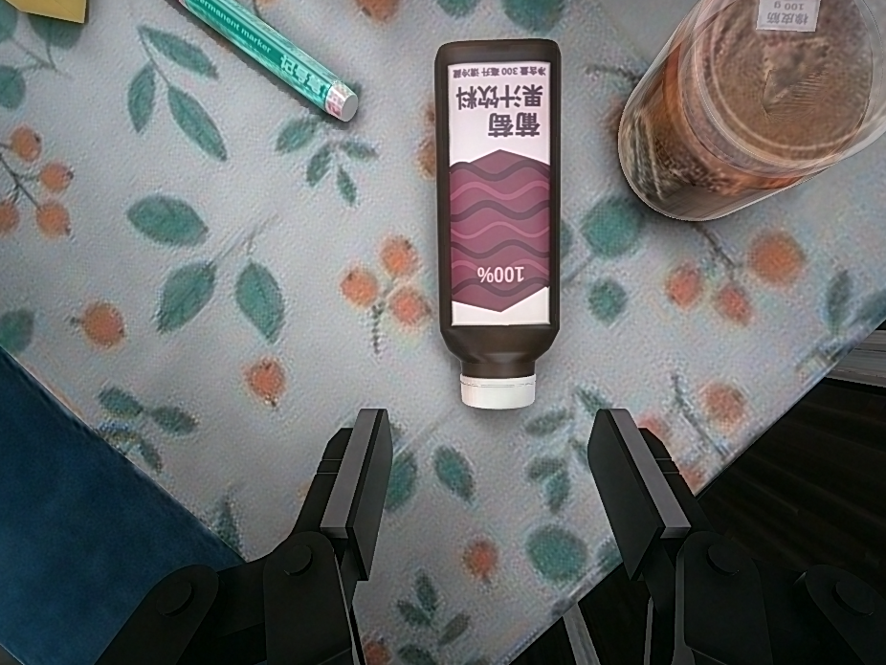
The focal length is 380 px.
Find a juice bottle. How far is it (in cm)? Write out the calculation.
Location: (521, 251)
Opposite edges: (498, 39), (498, 378)
Span in the image = 378 - 39 = 339 px
Actual span ~ 14.2 cm
Depth = focal length * actual span / span in the image = 380 * 14.2 / 339 = 15.9 cm
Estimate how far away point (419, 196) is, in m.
0.206
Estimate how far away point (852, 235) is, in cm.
20.1
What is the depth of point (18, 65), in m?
0.204
